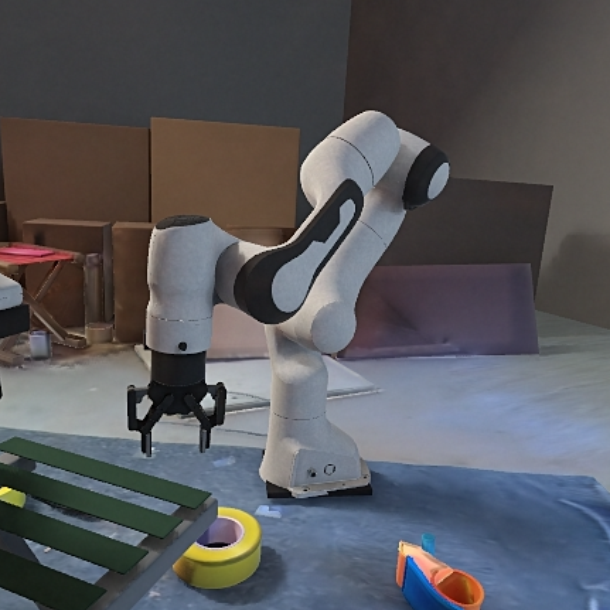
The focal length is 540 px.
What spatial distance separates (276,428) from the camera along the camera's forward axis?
1.037m

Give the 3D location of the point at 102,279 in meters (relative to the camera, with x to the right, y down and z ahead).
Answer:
(-0.766, -0.095, 2.093)

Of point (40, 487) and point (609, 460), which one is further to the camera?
point (609, 460)

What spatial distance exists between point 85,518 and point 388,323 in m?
1.265

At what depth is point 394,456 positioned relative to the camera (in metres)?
1.230

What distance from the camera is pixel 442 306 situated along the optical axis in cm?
202.3

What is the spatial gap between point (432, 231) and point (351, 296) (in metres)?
1.262

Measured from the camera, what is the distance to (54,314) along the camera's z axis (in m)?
2.094

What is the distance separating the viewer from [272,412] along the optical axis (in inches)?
41.15

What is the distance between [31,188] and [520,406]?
2087 millimetres

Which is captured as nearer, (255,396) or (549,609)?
(549,609)

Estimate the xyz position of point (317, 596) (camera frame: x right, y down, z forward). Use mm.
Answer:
(19, 426, 782)

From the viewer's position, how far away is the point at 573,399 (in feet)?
5.396

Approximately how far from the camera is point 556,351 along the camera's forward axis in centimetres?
216.3

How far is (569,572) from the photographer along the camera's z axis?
85.3cm

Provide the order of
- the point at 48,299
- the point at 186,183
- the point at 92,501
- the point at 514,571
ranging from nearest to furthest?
the point at 92,501
the point at 514,571
the point at 48,299
the point at 186,183

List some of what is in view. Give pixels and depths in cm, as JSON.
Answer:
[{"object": "tape dispenser", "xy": [429, 580], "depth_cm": 74.3}]

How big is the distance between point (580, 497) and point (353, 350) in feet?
3.127
